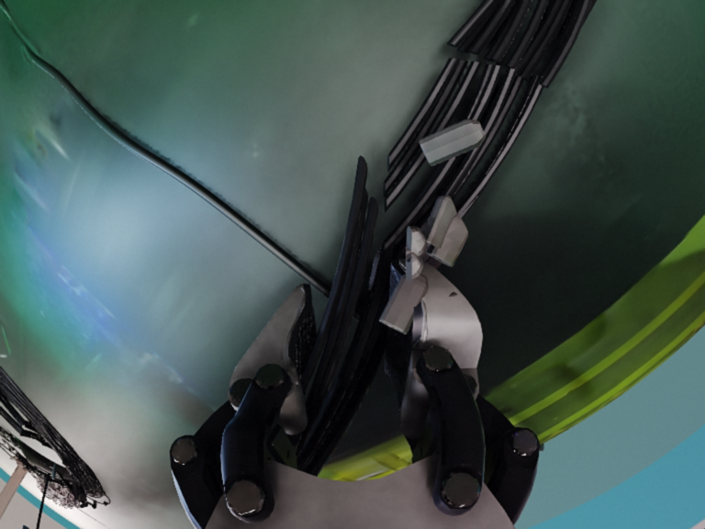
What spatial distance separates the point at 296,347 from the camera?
10.1cm

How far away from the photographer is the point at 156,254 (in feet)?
0.456

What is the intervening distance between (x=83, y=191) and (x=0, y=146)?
8.8 centimetres

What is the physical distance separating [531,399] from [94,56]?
0.928 ft

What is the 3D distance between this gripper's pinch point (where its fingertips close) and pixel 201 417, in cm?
15.7

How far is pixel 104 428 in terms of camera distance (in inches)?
9.57

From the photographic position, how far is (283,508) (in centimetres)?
5.6

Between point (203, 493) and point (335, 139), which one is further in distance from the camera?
point (335, 139)

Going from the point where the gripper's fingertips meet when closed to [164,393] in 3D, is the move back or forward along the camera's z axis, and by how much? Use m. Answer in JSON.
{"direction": "forward", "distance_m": 0.059}

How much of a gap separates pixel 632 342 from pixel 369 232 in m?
0.168

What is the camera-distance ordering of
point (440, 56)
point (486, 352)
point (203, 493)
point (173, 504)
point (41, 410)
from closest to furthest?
point (203, 493) < point (440, 56) < point (486, 352) < point (41, 410) < point (173, 504)

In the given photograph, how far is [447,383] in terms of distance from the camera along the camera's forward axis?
7.2cm

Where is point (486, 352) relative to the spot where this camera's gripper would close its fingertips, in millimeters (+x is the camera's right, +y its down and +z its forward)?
(66, 33, 16)

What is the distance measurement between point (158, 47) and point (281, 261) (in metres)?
0.102

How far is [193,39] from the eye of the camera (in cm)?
9.4

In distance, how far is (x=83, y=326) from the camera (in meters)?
0.172

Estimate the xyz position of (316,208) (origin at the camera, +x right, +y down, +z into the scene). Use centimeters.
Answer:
(-1.4, -2.1, 12.3)

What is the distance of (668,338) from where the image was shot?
138 millimetres

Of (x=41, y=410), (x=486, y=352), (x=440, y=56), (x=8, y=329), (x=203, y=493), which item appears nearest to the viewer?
(x=203, y=493)

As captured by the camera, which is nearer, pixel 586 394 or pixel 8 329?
pixel 586 394

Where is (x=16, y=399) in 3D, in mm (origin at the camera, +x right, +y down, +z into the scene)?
(-453, 181, 258)

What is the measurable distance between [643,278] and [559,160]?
8.4cm

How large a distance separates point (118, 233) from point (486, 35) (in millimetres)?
173

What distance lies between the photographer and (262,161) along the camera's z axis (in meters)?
0.116

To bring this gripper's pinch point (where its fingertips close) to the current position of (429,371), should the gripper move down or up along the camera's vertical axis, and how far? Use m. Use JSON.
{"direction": "down", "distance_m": 0.017}

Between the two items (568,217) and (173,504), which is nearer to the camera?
(568,217)

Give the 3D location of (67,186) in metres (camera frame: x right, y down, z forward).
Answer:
(-0.146, -0.040, 0.124)
